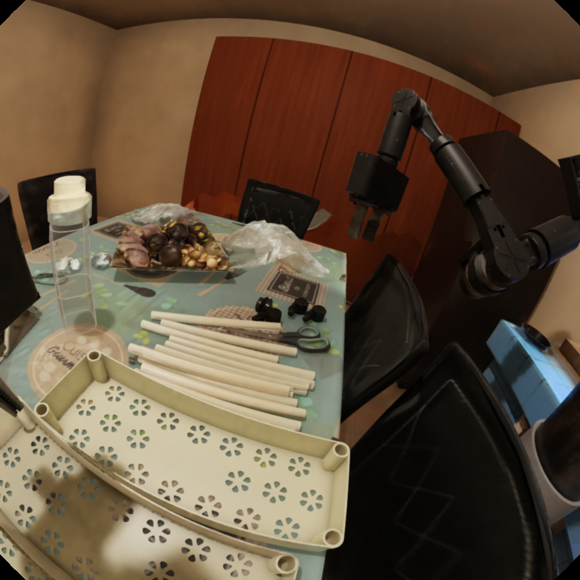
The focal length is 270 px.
> Camera-to-surface at (187, 387) range?
a. 630 millimetres b. 346 millimetres
b. 346 millimetres
> Which is the more distant of the crumpled clear plastic wrap located at (248, 243) and the cream tube located at (273, 346)?
a. the crumpled clear plastic wrap b. the cream tube
a. the crumpled clear plastic wrap
> Looking at this photo, is the surface at (152, 372) farther from the camera than the surface at (220, 546)?
a. No b. Yes
b. Yes
